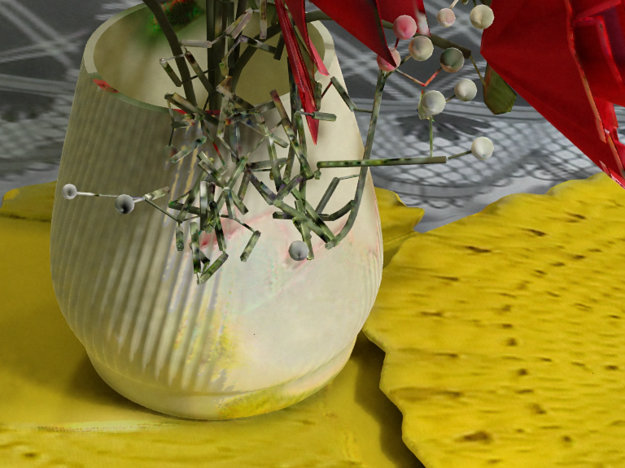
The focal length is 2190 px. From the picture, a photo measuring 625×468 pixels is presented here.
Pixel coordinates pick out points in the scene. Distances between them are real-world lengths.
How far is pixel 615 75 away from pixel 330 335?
0.499ft

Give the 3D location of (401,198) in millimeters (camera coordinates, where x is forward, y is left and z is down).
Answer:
(962, -39, -16)

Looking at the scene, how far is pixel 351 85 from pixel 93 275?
0.28 meters

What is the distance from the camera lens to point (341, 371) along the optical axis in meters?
0.85

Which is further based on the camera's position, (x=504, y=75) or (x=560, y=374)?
(x=560, y=374)

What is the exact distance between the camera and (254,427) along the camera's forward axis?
0.82 metres

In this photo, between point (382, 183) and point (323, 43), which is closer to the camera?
point (323, 43)

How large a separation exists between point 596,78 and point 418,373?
0.15 metres

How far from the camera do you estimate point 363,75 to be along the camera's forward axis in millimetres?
1051

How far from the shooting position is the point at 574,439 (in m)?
0.80

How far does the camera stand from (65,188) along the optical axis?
67.5cm

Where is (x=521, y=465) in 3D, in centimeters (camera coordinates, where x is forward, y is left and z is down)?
(78.9, -7.5, 8.4)

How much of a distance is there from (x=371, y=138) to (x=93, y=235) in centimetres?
13.4

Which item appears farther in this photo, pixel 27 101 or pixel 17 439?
pixel 27 101

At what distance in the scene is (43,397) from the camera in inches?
33.00

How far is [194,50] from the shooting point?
84.9 centimetres

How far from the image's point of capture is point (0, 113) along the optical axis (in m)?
1.03
